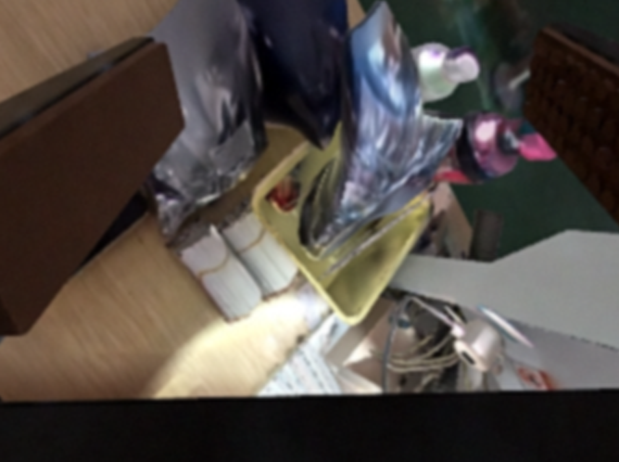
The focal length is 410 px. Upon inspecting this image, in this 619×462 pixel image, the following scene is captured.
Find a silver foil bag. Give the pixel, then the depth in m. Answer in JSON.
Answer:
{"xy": [381, 55], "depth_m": 0.403}

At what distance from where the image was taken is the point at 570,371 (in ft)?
1.348

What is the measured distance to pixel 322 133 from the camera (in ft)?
1.527

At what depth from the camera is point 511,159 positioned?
0.523 metres

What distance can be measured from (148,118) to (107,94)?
0.044 ft

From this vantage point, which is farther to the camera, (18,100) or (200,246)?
(200,246)

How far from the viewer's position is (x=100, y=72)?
0.067m

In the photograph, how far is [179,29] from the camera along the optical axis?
41.1 cm

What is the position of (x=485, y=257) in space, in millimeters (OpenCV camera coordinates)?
(239, 21, 561)

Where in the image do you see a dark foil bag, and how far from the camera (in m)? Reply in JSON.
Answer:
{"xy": [283, 7], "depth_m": 0.416}

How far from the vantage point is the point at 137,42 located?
7.8 cm

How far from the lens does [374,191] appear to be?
1.388 feet

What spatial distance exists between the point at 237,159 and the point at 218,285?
0.453 ft

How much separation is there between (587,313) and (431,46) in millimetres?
316

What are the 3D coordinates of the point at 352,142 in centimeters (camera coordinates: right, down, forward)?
(4.7, -9.9, 41.2)

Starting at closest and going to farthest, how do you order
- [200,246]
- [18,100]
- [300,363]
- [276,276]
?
[18,100]
[200,246]
[276,276]
[300,363]

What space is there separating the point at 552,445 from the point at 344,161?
41.9 cm

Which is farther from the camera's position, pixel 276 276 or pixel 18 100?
pixel 276 276

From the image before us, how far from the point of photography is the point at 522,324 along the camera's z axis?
0.417 m
